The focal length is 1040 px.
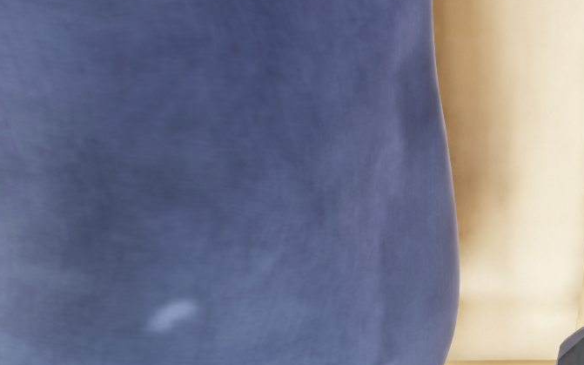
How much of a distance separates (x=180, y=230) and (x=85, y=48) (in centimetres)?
2.2

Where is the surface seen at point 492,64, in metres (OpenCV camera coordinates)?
(0.028, -0.017, 0.147)

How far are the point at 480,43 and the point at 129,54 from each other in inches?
2.35

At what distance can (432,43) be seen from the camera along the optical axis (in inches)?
4.59

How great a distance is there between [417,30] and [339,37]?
10 mm

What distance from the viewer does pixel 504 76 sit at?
0.148m

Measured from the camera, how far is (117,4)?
0.335ft

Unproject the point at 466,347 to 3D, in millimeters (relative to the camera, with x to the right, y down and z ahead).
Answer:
(29, 27, 169)

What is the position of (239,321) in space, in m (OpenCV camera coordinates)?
(-0.006, 0.016, 0.117)

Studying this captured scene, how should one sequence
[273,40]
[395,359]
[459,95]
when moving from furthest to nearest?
1. [459,95]
2. [395,359]
3. [273,40]

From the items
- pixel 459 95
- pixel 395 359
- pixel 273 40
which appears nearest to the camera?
pixel 273 40

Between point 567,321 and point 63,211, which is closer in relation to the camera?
point 63,211

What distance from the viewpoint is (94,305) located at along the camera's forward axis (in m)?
0.115

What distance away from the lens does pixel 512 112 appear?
0.494 feet

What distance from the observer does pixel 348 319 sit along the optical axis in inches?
4.79

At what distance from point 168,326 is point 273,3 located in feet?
0.126

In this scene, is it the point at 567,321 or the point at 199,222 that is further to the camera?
the point at 567,321

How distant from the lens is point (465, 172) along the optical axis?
0.155 m

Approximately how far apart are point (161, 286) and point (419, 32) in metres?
0.039

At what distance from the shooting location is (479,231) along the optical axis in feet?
0.523

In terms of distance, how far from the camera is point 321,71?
0.352ft

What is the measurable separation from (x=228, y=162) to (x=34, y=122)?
21 mm
